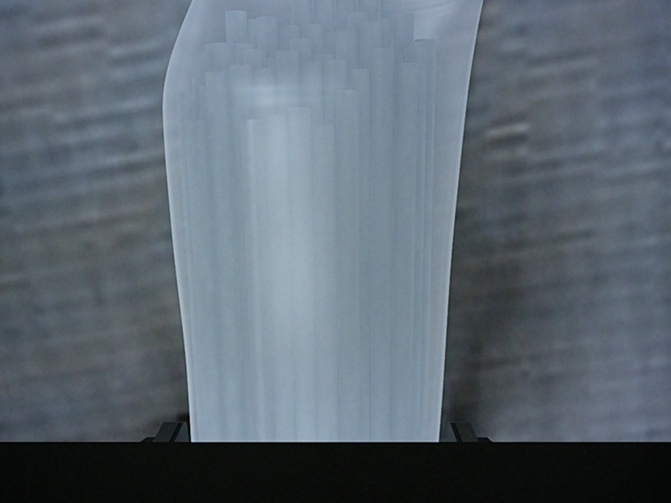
the spot at pixel column 567, row 413 observed depth: 21.3 centimeters
depth of the spot at pixel column 103, row 115: 19.3 centimeters
distance the spot at pixel column 166, row 25 to the spot at pixel column 57, row 278: 8.7 centimeters
distance camera to the spot at pixel column 640, row 317: 20.5 centimeters
camera-to-spot at pixel column 654, row 396 distance: 21.1 centimeters
the spot at pixel column 166, row 25 range from camera: 18.7 centimeters
